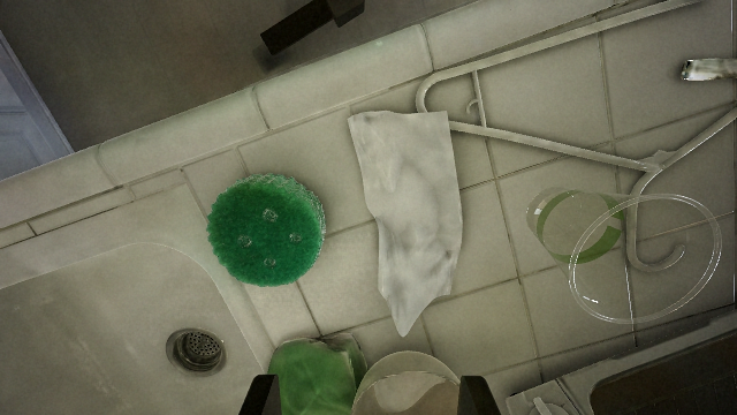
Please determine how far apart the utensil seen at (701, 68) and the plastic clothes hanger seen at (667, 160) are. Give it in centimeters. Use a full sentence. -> The actual distance between the utensil seen at (701, 68) and the plastic clothes hanger seen at (667, 160) is close to 8.1 centimetres.
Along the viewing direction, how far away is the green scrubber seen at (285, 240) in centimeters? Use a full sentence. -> From the viewpoint of this photo, the green scrubber seen at (285, 240) is 28.3 centimetres away.
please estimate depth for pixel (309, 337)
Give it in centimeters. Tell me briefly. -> The depth of pixel (309, 337) is 35.9 centimetres.
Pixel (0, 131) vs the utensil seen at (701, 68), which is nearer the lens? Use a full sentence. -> Looking at pixel (0, 131) and the utensil seen at (701, 68), what sits nearer the lens is the utensil seen at (701, 68).
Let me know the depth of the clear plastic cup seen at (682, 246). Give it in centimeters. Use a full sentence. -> From the lens, the clear plastic cup seen at (682, 246) is about 23.4 centimetres away.
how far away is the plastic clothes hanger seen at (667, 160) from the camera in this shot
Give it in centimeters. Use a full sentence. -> The z-distance from the camera to the plastic clothes hanger seen at (667, 160) is 30.4 centimetres.
